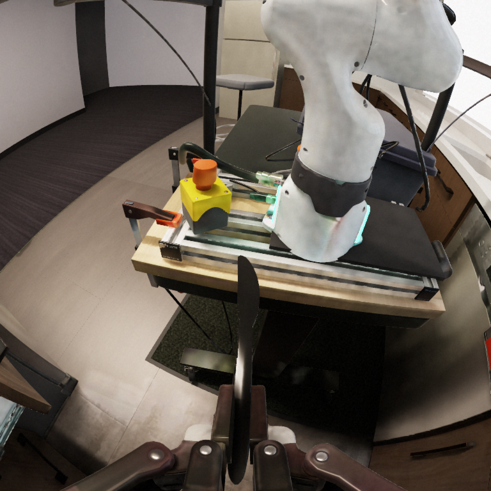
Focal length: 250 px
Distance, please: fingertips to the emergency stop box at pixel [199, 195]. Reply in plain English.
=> From the end effector fingertips to the emergency stop box it is 29 cm.
